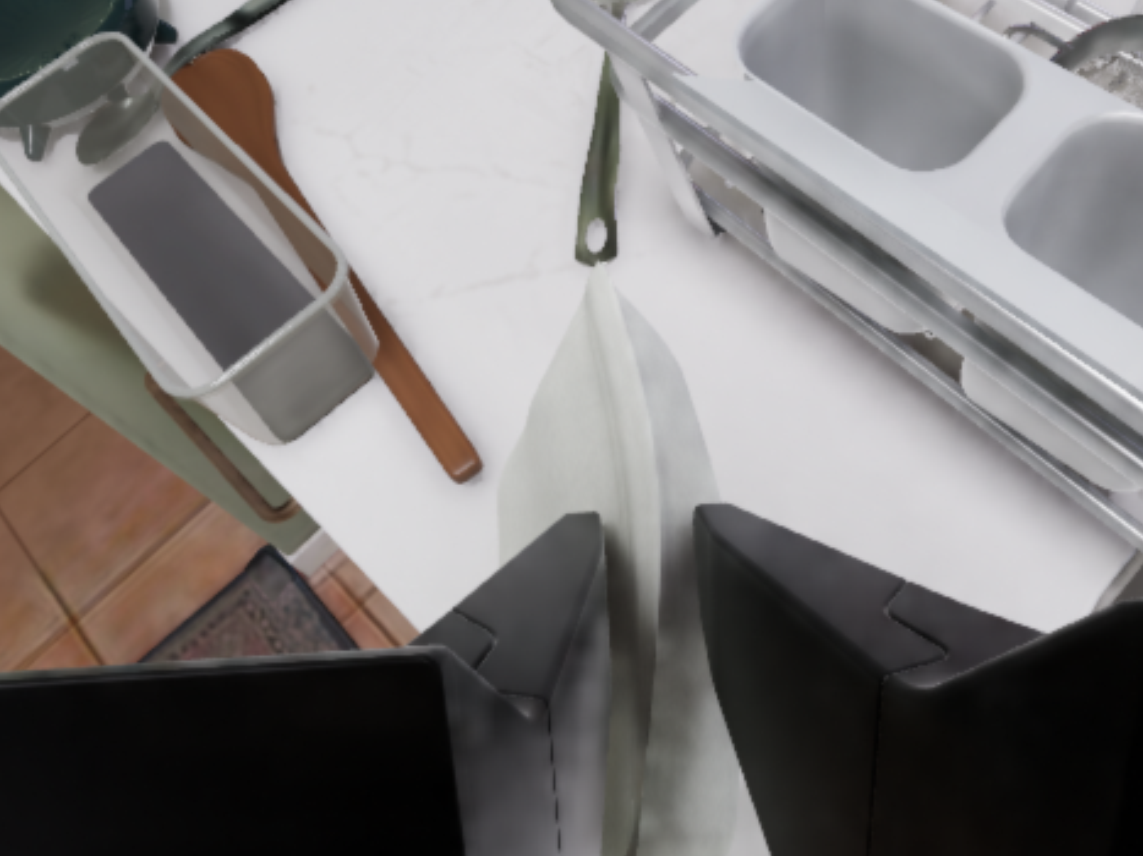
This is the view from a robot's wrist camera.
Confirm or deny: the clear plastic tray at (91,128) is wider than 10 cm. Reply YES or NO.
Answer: NO.
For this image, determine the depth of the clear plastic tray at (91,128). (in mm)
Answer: The depth is 452 mm.
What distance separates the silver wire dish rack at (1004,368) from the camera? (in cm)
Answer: Approximately 24.0 cm.
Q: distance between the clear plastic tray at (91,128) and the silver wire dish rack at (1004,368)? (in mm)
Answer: The distance is about 437 mm.
